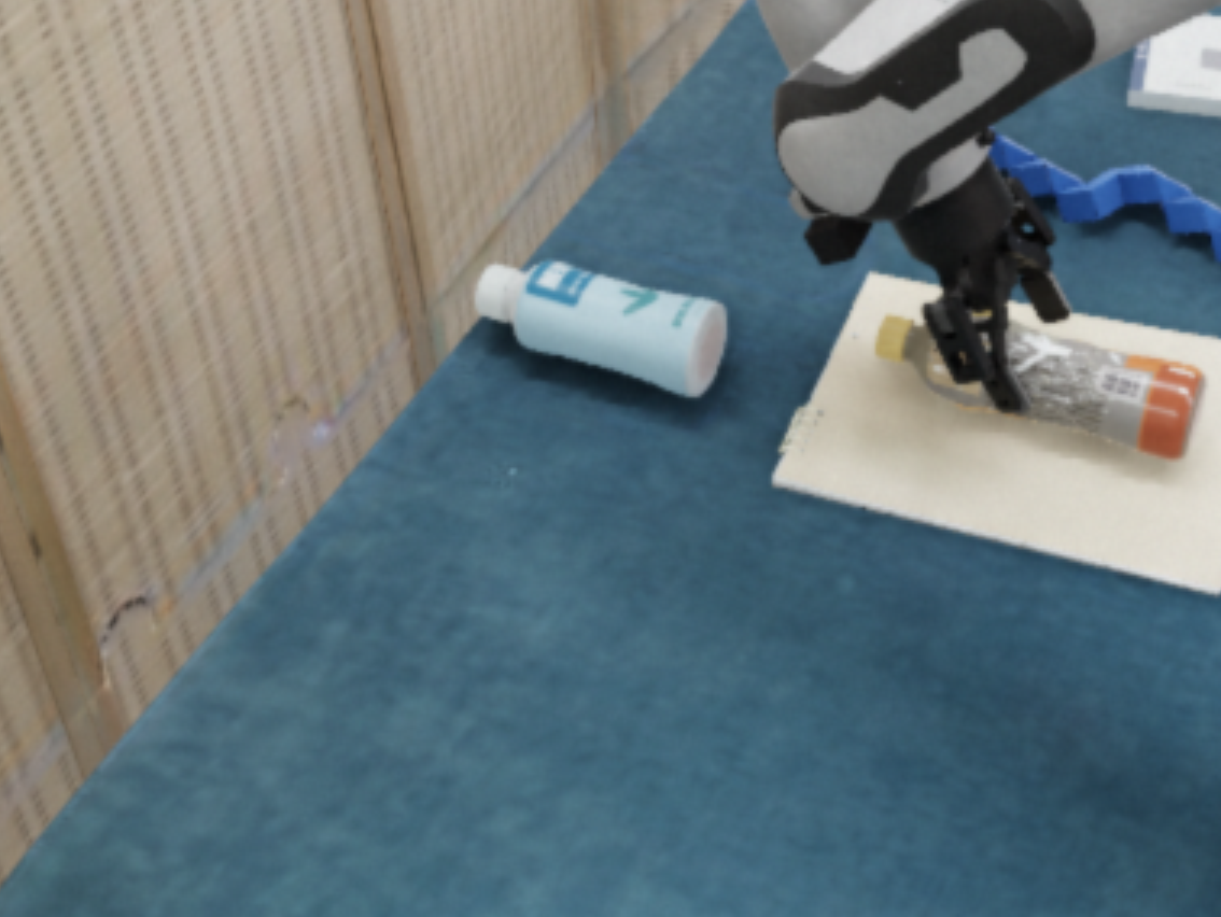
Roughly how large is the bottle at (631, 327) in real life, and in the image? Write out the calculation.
Physical span ≈ 15.4 cm
Endpoints: (507, 289), (721, 355)
Apparent span = √((721 - 507)² + (355 - 289)²) = 224 px
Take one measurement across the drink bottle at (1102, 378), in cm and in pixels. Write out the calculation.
Physical span ≈ 5.6 cm
Endpoints: (1088, 432), (1110, 348)
Apparent span = √((1110 - 1088)² + (432 - 348)²) = 87 px
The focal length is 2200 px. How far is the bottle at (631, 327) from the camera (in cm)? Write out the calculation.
Depth = focal length · physical span / apparent span = 2200 · 15.4 / 224 = 151.2 cm
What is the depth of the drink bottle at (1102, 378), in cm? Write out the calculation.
Depth = focal length · physical span / apparent span = 2200 · 5.6 / 87 = 141.6 cm
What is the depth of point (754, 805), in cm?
124.4
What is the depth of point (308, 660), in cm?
132.8
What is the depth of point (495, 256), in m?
2.38
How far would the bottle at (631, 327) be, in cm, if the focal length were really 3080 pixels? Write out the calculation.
Depth = focal length · physical span / apparent span = 3080 · 15.4 / 224 = 211.8 cm
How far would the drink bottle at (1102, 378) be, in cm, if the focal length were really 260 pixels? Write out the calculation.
Depth = focal length · physical span / apparent span = 260 · 5.6 / 87 = 16.7 cm
